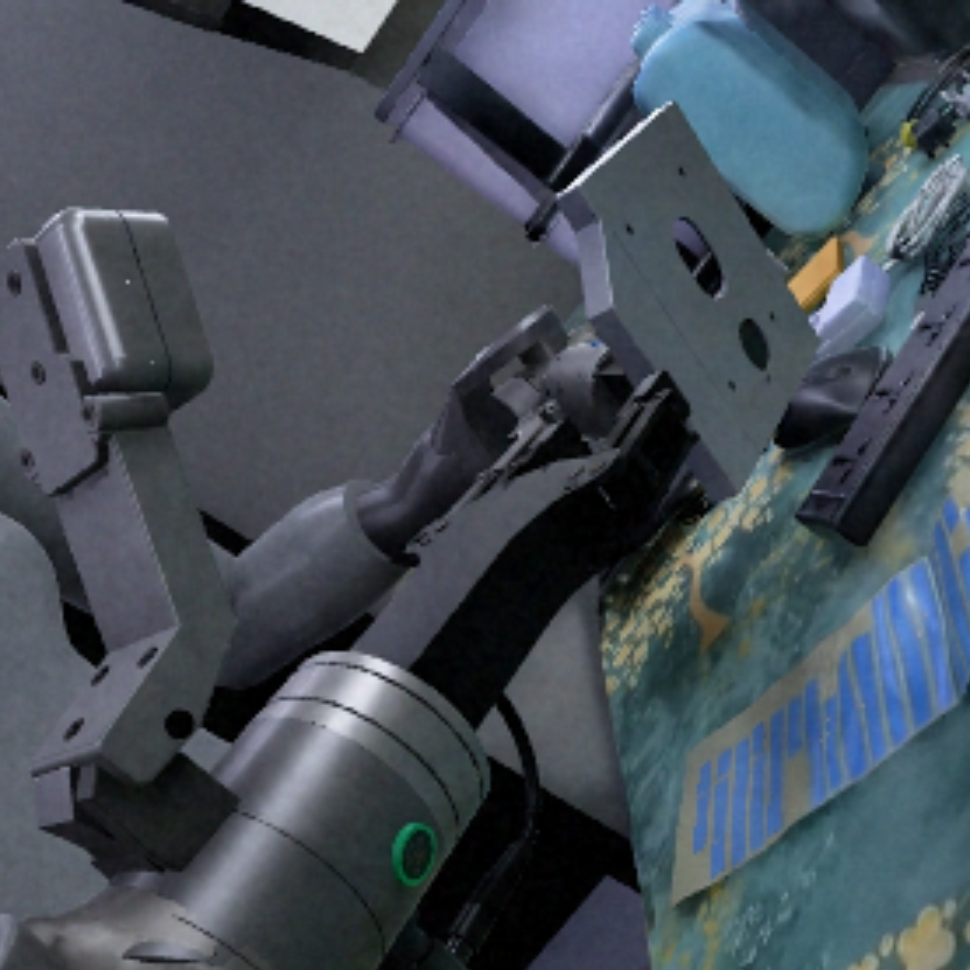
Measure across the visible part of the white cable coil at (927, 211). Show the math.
Physical span: about 7.6 cm
Edge pixels: (889, 256), (964, 168)
Span in pixels = sqrt((964 - 889)^2 + (256 - 168)^2) = 116 px
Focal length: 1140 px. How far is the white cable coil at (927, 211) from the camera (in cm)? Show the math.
Distance = focal length * physical span / span in pixels = 1140 * 7.6 / 116 = 74.7 cm
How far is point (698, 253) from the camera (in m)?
1.239
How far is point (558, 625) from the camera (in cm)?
162.2
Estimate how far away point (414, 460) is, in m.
0.757
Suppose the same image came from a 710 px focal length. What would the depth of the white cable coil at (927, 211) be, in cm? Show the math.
Distance = focal length * physical span / span in pixels = 710 * 7.6 / 116 = 46.5 cm
